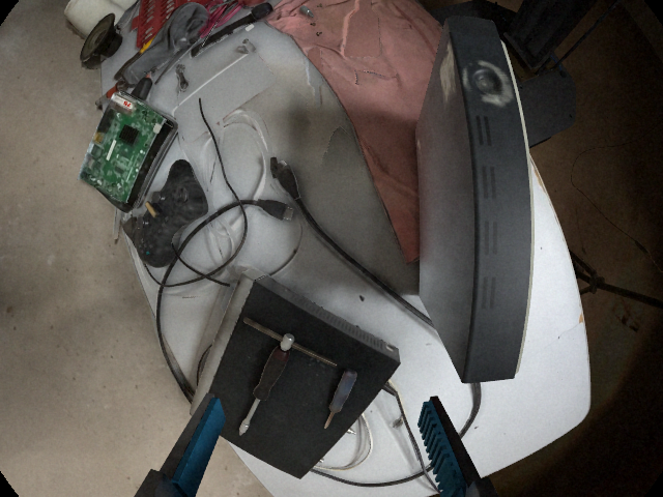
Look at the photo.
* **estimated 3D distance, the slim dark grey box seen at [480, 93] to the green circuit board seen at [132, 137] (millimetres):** 457
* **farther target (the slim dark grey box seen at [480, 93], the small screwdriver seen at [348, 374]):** small screwdriver
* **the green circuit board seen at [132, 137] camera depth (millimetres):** 329
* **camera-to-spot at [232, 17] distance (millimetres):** 337
